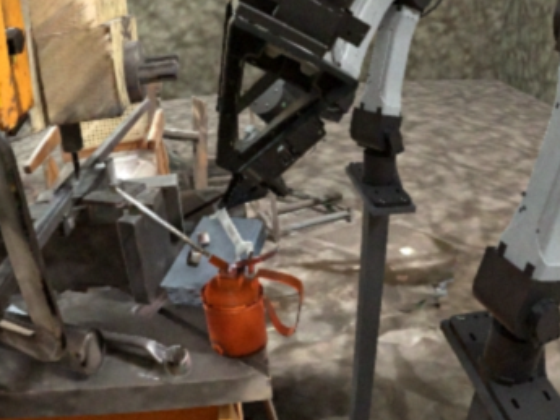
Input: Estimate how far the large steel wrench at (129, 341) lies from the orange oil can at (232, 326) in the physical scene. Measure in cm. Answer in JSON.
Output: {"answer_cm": 12.7}
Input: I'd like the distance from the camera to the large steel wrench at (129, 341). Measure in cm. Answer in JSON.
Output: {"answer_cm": 56.7}
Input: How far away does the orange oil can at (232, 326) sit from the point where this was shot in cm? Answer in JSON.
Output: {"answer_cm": 55.8}
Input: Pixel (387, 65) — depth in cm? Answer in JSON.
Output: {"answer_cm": 84.4}
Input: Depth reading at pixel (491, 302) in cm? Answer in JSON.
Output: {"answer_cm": 44.7}
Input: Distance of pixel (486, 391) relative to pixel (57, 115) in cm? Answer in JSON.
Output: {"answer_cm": 58.0}
